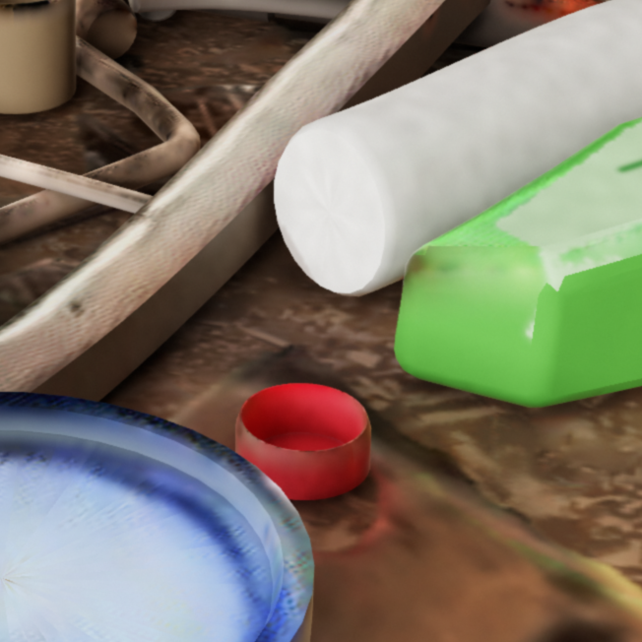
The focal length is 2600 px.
Between the red cap near [315, 445] and the bent metal rod near [151, 168], the lens is nearest to the red cap.
From where the picture was taken, the point at [306, 582] is about 20.1 in away.
Going straight from the red cap near [315, 445] to the bent metal rod near [151, 168] covers 5.9 in.
The scene depth at the point at [102, 576] is 20.4 in.
